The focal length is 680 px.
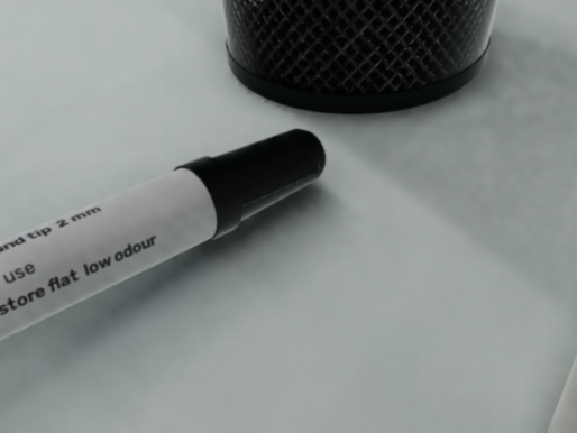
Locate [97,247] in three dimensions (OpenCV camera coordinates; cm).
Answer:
(-3.4, 0.5, 11.7)

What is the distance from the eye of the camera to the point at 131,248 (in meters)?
0.12

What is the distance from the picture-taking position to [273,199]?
14.4 centimetres

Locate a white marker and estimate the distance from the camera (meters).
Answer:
(36, 275), 0.110 meters

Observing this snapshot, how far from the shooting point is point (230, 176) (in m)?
0.13

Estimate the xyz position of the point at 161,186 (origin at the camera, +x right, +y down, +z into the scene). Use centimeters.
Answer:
(-2.5, -0.6, 12.8)

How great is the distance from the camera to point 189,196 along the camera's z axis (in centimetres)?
12.8

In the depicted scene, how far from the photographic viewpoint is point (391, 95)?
0.587ft

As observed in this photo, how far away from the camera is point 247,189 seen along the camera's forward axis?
13.5 centimetres

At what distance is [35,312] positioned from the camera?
11.1cm

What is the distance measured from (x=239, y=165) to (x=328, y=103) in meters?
0.05

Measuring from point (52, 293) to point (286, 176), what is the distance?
53mm

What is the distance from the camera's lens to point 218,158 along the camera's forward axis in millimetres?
138
